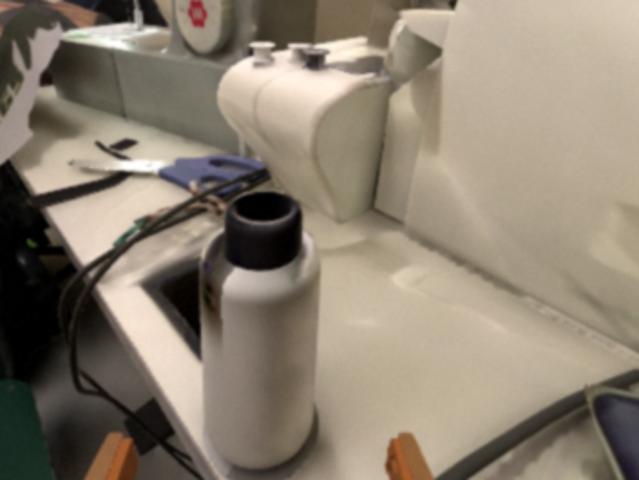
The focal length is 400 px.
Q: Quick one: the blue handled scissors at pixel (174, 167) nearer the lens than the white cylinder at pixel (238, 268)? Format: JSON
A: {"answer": false}
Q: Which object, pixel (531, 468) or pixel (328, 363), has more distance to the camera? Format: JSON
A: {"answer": "pixel (328, 363)"}
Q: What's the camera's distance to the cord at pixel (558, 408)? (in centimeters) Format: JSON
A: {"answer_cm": 20.2}
